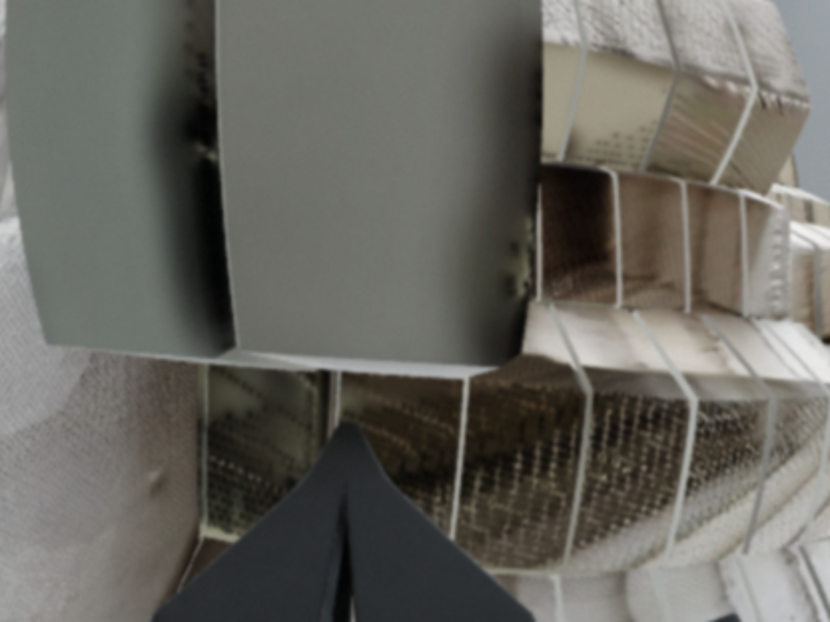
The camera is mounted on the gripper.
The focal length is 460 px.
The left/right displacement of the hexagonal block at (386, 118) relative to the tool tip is 0.008 meters right.
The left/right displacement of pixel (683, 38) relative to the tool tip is 0.252 meters right.
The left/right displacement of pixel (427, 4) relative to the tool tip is 0.017 meters right.
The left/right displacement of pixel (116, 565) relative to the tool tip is 0.102 meters left.
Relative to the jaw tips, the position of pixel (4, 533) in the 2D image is lower.
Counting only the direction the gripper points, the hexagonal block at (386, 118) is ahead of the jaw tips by 0.012 meters.
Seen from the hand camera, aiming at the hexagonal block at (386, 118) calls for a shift up.
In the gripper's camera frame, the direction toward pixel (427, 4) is up.
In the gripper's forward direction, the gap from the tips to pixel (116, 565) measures 0.010 meters.
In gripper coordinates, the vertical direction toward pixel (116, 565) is down.
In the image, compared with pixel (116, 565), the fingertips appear higher.
